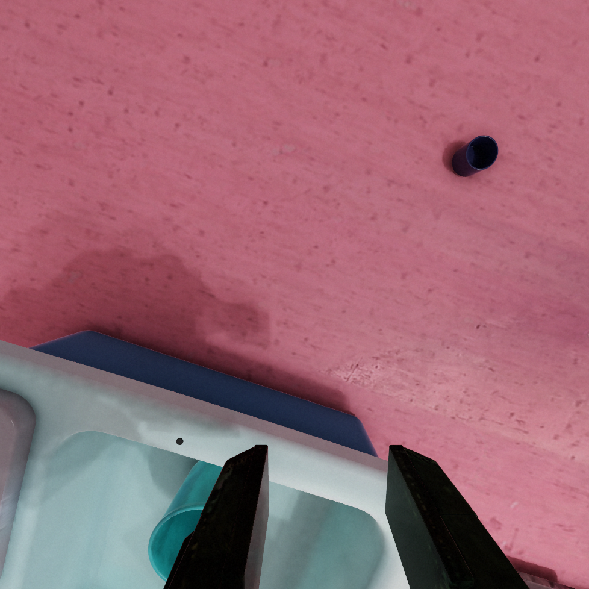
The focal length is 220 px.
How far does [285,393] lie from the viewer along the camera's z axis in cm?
18.8

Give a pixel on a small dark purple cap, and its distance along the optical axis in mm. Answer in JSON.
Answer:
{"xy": [474, 153], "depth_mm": 162}

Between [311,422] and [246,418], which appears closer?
[246,418]

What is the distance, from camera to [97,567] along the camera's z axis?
0.626ft

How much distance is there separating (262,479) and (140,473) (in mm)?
182

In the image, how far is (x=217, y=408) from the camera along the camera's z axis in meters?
0.12

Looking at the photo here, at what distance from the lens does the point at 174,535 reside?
151 mm

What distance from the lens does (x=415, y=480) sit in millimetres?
64

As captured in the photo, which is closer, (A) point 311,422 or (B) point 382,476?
(B) point 382,476

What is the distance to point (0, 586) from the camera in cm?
11.9

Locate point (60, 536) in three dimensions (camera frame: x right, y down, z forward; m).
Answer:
(-0.144, 0.150, 0.139)

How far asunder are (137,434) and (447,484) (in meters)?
0.13

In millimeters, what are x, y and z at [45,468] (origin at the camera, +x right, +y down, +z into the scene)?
(-123, 87, 111)

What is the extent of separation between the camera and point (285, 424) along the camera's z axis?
5.97 inches

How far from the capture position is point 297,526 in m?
0.19

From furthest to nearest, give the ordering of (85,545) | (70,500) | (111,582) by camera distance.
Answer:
(111,582)
(85,545)
(70,500)

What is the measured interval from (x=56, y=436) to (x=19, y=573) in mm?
87

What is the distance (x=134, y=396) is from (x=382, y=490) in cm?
13.1
